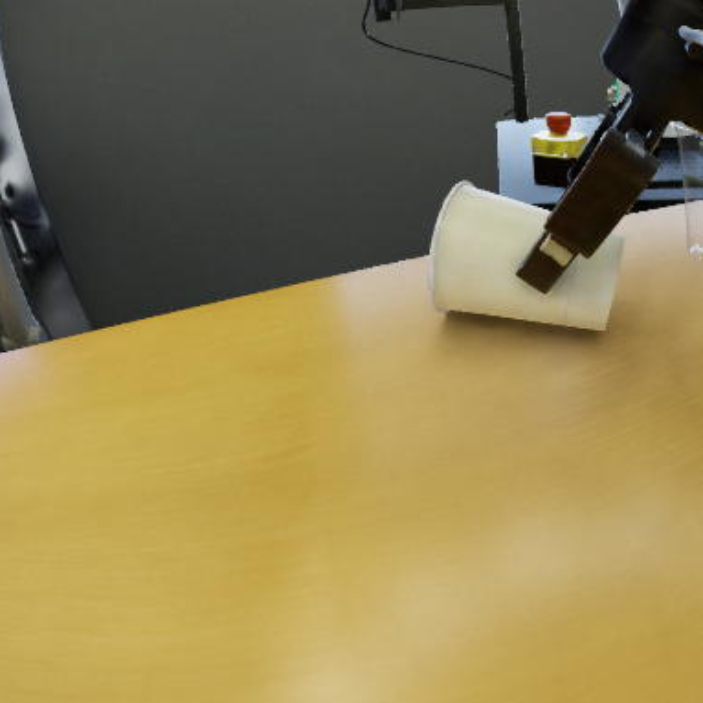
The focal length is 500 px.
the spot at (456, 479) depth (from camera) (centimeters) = 22
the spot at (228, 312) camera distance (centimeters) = 40
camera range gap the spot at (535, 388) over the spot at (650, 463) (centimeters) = 6
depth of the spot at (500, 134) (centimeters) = 98
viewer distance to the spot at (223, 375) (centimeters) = 33
